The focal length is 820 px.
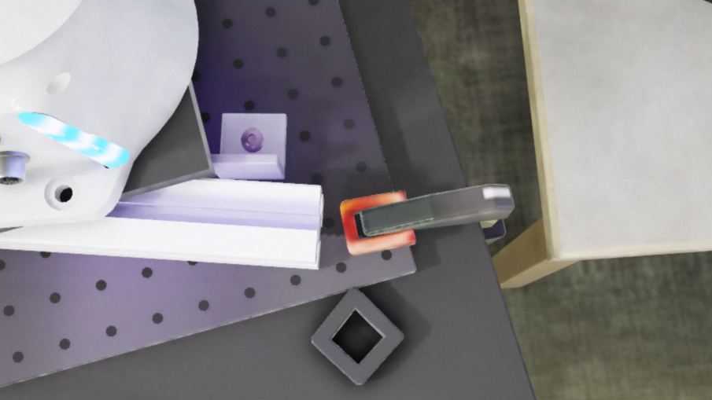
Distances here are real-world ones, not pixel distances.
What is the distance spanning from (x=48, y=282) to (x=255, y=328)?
11.3cm

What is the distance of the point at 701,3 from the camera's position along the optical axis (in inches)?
31.36

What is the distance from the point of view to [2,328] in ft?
1.405

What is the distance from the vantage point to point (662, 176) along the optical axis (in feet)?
2.507

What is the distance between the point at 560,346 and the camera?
1.169 m

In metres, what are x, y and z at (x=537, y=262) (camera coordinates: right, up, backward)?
(0.190, -0.066, -0.857)

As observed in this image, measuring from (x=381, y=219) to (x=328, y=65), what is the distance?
96 mm

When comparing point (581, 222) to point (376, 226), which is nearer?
point (376, 226)

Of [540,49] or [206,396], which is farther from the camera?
[540,49]

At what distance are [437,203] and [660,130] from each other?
43.8cm

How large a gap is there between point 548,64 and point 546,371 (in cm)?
53.7

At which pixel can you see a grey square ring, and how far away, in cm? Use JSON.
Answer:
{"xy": [389, 343], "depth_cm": 42.5}

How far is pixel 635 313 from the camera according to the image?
117.6cm

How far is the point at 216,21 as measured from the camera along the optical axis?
18.15 inches

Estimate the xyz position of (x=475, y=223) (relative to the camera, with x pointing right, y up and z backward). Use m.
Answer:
(0.066, -0.013, -0.451)

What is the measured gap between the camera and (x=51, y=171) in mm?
385

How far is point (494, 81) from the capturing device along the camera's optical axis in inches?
49.12

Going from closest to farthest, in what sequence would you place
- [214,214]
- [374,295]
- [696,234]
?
[214,214]
[374,295]
[696,234]
